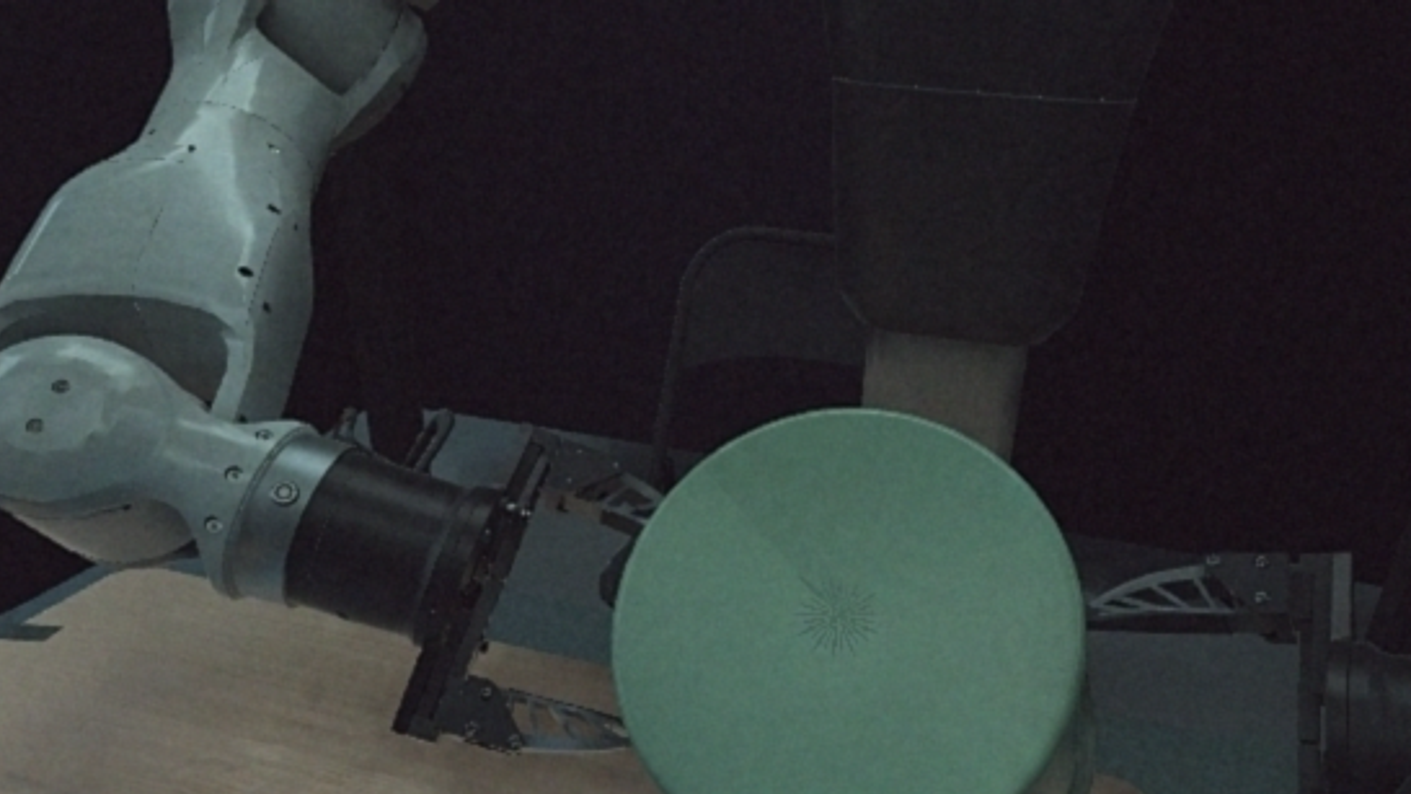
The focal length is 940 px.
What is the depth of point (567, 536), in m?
2.024
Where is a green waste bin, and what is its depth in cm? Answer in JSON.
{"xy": [859, 769], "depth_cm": 30.6}
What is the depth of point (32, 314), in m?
0.401
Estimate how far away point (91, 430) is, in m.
0.353
